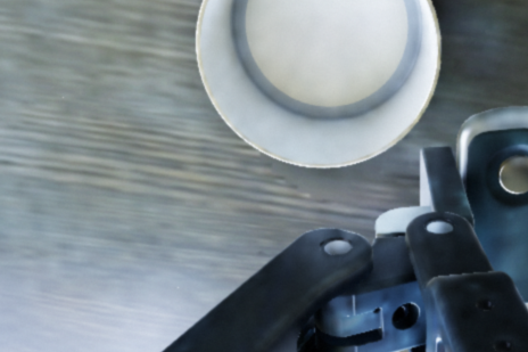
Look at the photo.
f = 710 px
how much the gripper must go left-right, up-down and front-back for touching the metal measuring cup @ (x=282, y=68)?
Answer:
Left by 6.3 centimeters; up by 0.2 centimeters; forward by 8.6 centimeters.
